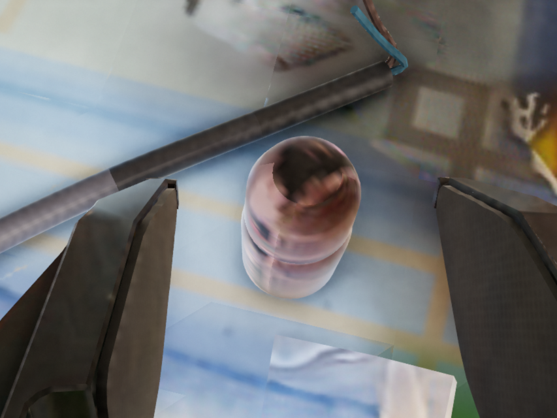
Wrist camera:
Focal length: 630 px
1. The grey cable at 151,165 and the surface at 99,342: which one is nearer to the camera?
surface at 99,342
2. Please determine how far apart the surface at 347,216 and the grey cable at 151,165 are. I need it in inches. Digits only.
2.1
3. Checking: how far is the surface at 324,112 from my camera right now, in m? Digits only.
0.150
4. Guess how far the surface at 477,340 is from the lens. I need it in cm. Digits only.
8.8
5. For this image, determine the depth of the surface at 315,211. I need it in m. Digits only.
0.101
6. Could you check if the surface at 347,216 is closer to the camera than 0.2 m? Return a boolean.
true
